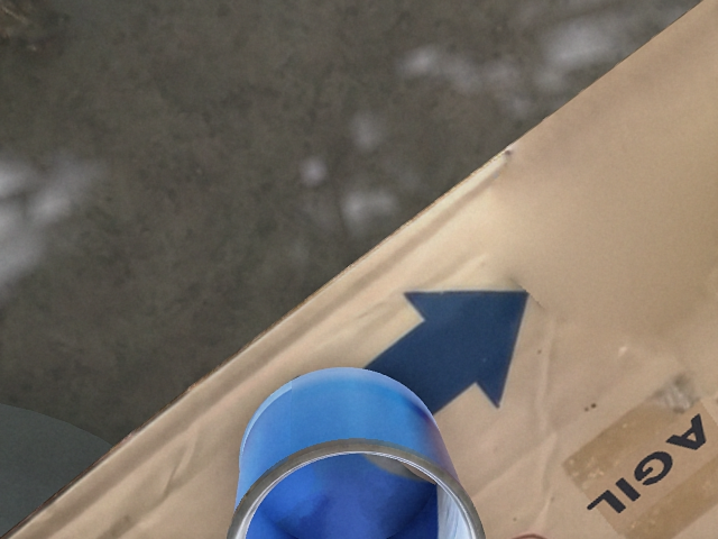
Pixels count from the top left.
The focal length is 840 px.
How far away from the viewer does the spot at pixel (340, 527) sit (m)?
0.282
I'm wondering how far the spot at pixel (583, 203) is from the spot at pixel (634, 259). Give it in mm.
25
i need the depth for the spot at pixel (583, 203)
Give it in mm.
263
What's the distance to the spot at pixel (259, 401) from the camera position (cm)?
27.1
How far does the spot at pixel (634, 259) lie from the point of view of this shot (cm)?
26.8
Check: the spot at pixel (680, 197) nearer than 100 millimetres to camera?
no
